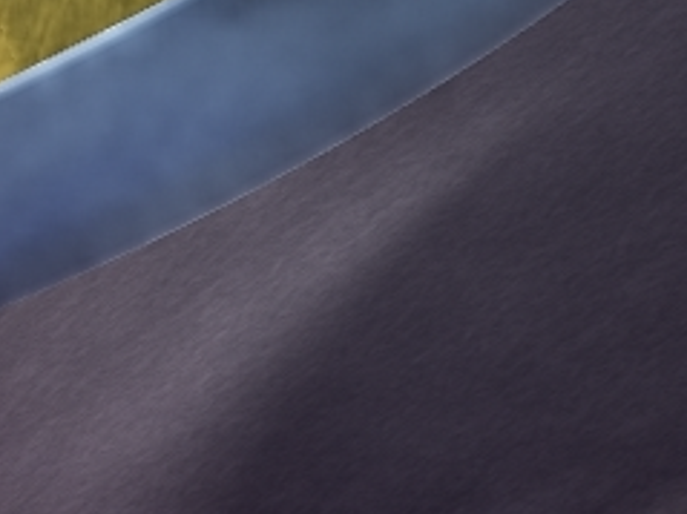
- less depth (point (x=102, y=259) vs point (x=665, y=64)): Point (x=102, y=259)
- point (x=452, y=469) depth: 609 millimeters
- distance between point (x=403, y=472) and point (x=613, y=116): 70 millimeters
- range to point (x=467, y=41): 489 millimeters
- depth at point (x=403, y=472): 614 millimeters
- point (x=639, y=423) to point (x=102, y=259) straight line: 114 millimeters
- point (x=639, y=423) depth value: 594 millimeters
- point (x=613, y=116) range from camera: 668 millimeters
